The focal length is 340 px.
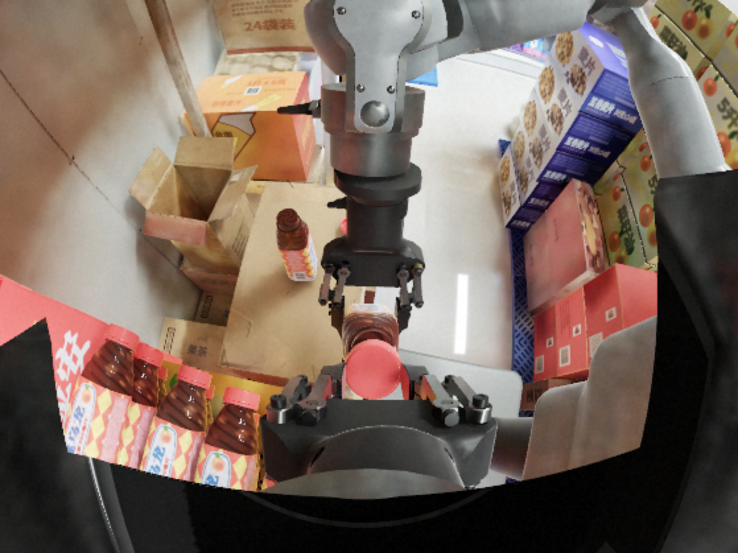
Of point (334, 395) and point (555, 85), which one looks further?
point (555, 85)

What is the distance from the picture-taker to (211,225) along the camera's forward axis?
2.604 ft

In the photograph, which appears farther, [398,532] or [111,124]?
[111,124]

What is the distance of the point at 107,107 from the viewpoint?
0.597 m

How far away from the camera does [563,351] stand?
1.231 metres

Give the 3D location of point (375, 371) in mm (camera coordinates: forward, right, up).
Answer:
(218, 5, -63)

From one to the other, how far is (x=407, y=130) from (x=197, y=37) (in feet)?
3.866

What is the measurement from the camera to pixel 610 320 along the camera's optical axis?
0.955m

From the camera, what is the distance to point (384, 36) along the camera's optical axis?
14.8 cm

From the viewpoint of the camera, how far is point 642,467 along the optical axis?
0.014 metres

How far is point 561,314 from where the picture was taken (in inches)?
50.92

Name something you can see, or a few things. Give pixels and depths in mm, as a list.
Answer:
- stacked tea bottle (235, 438): 290 mm
- open cardboard box (218, 205): 782 mm

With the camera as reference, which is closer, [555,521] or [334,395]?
[555,521]

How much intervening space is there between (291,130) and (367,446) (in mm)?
1071

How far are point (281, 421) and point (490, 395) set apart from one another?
1247 mm

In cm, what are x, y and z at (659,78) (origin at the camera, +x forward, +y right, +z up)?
(21.5, 30.1, 20.3)

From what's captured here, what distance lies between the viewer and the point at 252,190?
1.307 m

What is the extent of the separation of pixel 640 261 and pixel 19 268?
182.4 centimetres
